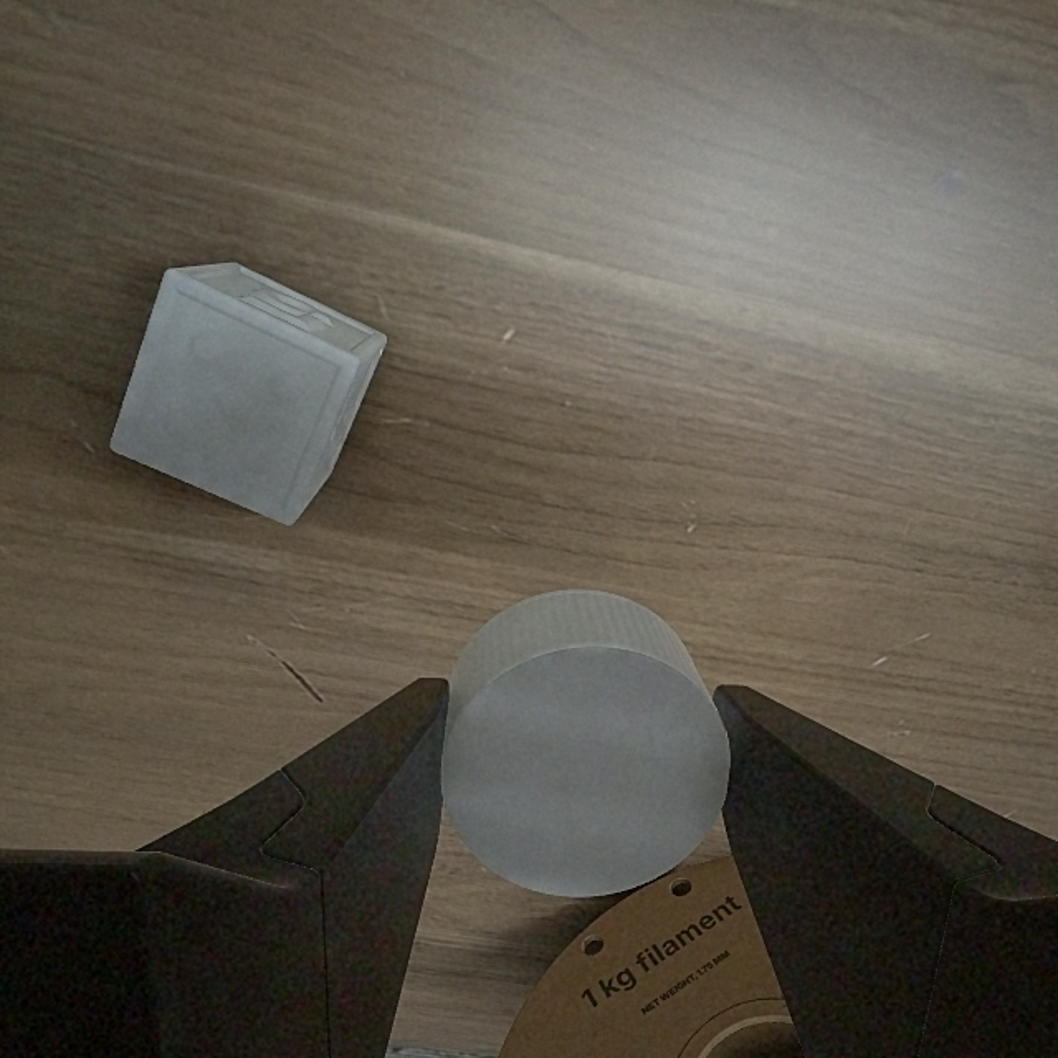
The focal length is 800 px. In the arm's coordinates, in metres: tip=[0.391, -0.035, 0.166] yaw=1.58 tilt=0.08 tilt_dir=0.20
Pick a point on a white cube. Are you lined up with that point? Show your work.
White cube: pixel (235, 414)
Where the gripper would land: (533, 430)
Offset right in the image ≈ -0.082 m
Offset up in the image ≈ 0.015 m
Image right, in the arm's axes = (cos(yaw), sin(yaw)) = (cos(1.58), sin(1.58)) = (-0.009, 1.000)
Image up, in the arm's axes = (-sin(yaw), cos(yaw)) = (-1.000, -0.009)
Move = offset right × image right + offset up × image up = -0.082 × (-0.009, 1.000) + 0.015 × (-1.000, -0.009) = (-0.014, -0.082) m
Target = tip + move = (0.391, -0.035) + (-0.014, -0.082) = (0.377, -0.117) m
Length of the move = √((-0.014)² + (-0.082)²) = 0.083 m
Lined up (within 0.02 m)? 0.083 ≥ 0.02, so no
